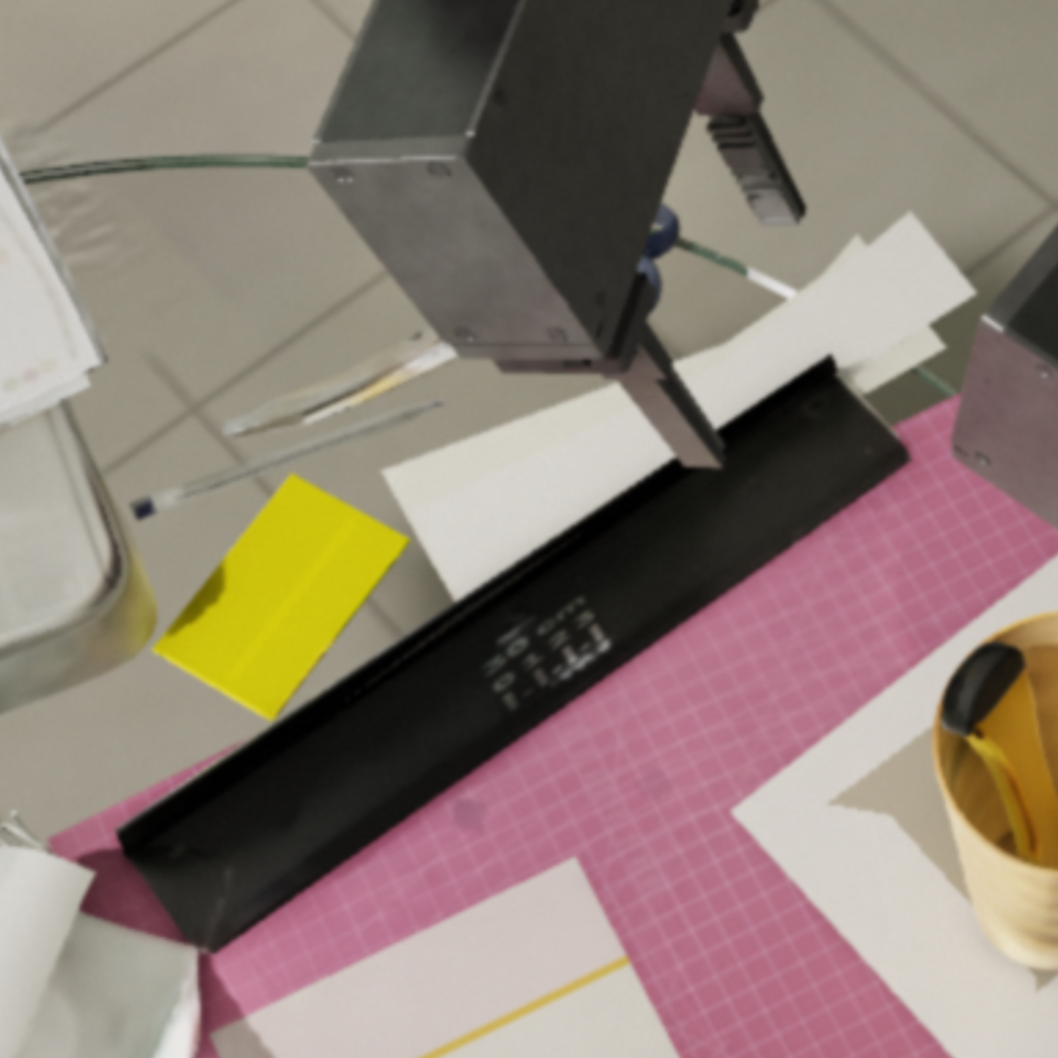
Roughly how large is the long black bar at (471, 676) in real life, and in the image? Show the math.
True span ≈ 34.1 cm
Endpoints: (157, 896), (865, 401)
Span in pixels = √((865 - 157)² + (896 - 401)²) = 864 px
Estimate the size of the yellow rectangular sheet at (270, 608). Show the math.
True span ≈ 9.3 cm
Endpoints: (211, 686), (349, 506)
Span in pixels = √((349 - 211)² + (686 - 506)²) = 227 px
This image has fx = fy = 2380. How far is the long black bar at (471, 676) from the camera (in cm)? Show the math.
Distance = focal length × true span / span in pixels = 2380 × 34.1 / 864 = 93.9 cm
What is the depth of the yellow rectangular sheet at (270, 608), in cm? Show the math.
Distance = focal length × true span / span in pixels = 2380 × 9.3 / 227 = 97.5 cm
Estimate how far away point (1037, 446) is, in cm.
58.6
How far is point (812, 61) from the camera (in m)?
1.97
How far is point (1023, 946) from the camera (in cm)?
83.6
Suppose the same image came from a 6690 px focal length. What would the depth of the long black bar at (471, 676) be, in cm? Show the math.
Distance = focal length × true span / span in pixels = 6690 × 34.1 / 864 = 264.0 cm
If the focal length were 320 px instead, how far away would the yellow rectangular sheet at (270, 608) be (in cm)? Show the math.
Distance = focal length × true span / span in pixels = 320 × 9.3 / 227 = 13.1 cm
